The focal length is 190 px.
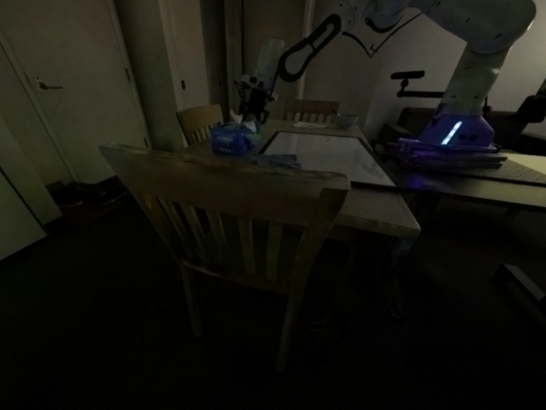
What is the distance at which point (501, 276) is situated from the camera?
1.303m

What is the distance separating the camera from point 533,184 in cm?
69.2

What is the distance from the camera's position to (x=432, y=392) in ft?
2.685

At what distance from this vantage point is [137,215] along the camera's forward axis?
1532 mm

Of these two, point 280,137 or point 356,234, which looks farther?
point 280,137

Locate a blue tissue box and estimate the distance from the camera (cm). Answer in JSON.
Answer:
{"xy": [230, 145], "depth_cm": 68.8}

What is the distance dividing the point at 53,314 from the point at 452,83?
195.6 centimetres

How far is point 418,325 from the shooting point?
1030mm

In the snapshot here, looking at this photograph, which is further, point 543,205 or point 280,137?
point 280,137

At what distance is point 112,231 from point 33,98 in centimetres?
129.1

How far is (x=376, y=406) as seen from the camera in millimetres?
758

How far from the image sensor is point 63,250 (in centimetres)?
114.8

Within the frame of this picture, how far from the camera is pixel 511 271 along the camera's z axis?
1254 mm

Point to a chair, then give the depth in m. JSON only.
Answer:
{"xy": [217, 251], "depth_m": 0.699}

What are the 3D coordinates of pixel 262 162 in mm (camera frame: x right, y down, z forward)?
(-41, -136, 588)

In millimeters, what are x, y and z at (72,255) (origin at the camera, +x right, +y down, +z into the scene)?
(-1345, 333, 1124)

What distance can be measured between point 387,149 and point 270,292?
937 mm

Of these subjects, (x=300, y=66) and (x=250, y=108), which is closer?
(x=300, y=66)

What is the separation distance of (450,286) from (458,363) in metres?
0.460
